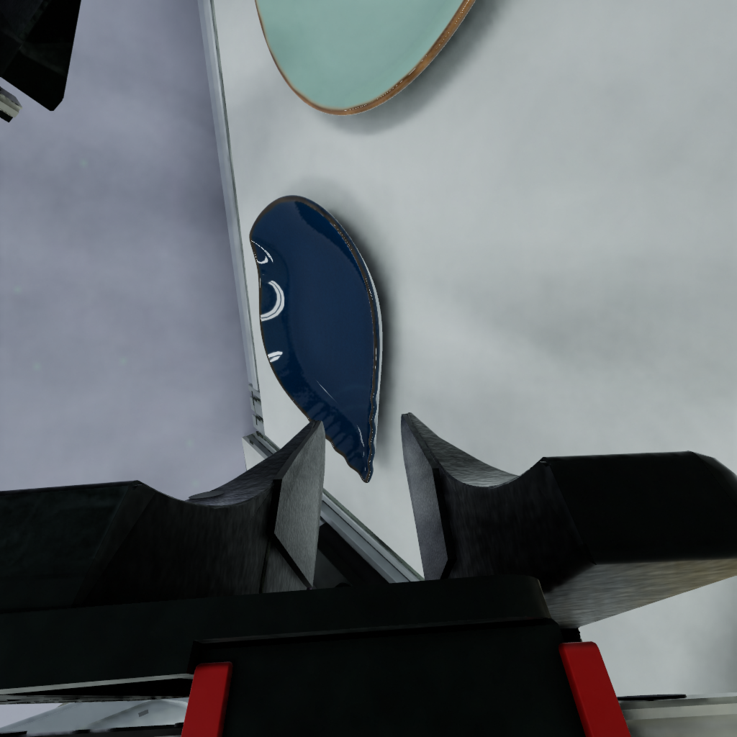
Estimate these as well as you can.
Which one is closer up, the dark blue container at (329, 324) or the point at (649, 447)?
The point at (649, 447)
Which one is closer up, the point at (301, 261) or the point at (20, 344)?
The point at (301, 261)
Which one is closer up, the point at (189, 20) or the point at (160, 700)?
The point at (160, 700)
Which one is closer up, the point at (678, 60) or the point at (427, 457)?
The point at (427, 457)
what is distance between the point at (427, 457) and the point at (20, 344)
Approx. 42.0 cm
Estimate how far the dark blue container at (329, 324) lies from the point at (189, 20) in the physical scene.
Approx. 33.4 cm
